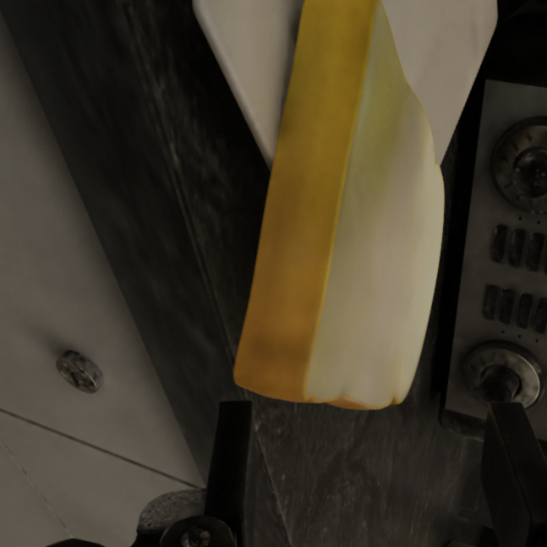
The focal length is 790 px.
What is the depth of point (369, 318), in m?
0.242
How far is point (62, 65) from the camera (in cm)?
19.4
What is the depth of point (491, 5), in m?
0.363
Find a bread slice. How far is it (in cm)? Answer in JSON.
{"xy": [332, 336], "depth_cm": 21.0}
